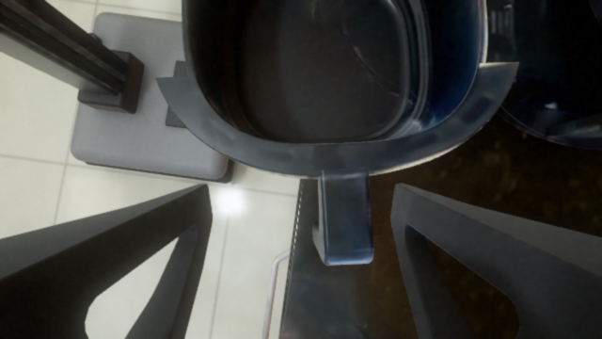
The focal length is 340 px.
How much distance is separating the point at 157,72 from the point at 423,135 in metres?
1.000

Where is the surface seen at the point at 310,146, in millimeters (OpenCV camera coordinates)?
(6, -13, 188)

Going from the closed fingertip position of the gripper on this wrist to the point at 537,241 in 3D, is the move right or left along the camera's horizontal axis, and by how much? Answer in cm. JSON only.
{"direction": "right", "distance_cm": 3.5}

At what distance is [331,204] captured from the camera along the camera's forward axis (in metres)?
0.183

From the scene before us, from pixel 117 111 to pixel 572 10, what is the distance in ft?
3.429

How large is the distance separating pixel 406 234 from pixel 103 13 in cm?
123.3

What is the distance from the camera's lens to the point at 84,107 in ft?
3.286

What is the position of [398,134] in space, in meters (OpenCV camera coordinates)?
(0.077, -0.028, 0.265)

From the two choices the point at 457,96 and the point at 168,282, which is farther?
the point at 457,96

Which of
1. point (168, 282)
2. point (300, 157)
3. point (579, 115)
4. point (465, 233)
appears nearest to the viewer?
point (465, 233)

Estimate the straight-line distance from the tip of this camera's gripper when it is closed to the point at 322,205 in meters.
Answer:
0.076

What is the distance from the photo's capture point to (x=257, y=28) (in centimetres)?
29.1

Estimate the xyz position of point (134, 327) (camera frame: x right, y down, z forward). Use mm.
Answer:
(-40, 38, 82)

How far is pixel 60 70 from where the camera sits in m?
0.736

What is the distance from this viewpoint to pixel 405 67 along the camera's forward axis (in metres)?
0.287

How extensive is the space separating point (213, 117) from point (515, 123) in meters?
0.232

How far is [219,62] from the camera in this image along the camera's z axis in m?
0.262

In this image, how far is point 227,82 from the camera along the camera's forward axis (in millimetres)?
269

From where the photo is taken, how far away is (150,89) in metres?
1.005

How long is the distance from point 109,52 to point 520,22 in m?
0.877

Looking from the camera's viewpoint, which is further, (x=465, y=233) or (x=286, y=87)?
(x=286, y=87)

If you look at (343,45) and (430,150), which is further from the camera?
(343,45)

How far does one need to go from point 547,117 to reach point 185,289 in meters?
0.290

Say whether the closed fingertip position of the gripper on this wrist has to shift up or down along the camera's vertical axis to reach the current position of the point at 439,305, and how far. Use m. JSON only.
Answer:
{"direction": "down", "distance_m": 0.024}

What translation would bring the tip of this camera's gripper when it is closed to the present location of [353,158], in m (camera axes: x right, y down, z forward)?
(0.029, -0.016, 0.076)

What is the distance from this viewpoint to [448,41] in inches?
9.26

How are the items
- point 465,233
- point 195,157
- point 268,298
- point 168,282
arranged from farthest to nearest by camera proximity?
point 195,157 > point 268,298 > point 168,282 > point 465,233
